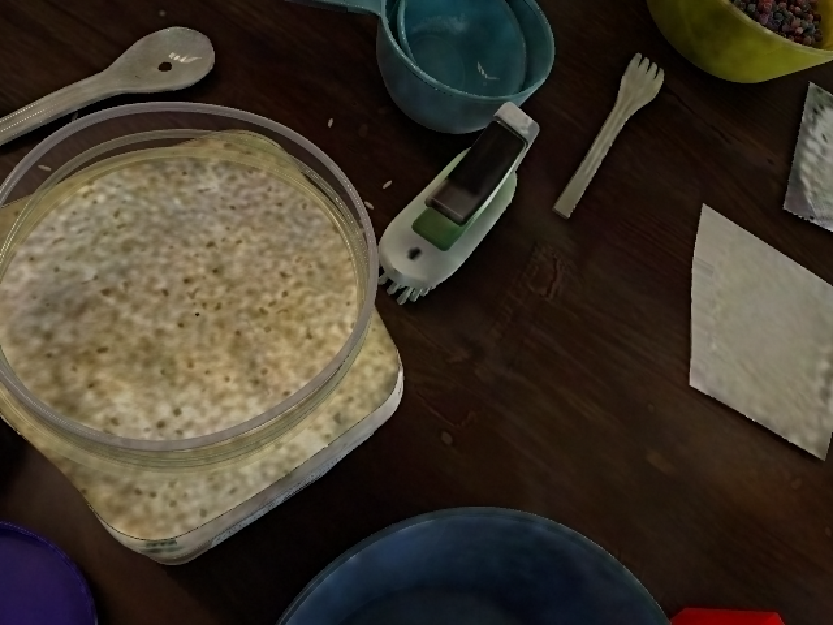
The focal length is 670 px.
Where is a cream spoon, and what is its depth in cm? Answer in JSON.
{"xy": [190, 54], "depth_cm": 34.5}
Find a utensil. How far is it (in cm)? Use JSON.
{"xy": [631, 89], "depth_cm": 42.1}
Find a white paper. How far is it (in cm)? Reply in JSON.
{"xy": [747, 347], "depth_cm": 38.9}
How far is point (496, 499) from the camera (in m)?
0.31
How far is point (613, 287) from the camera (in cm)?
37.8
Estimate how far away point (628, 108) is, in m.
0.42
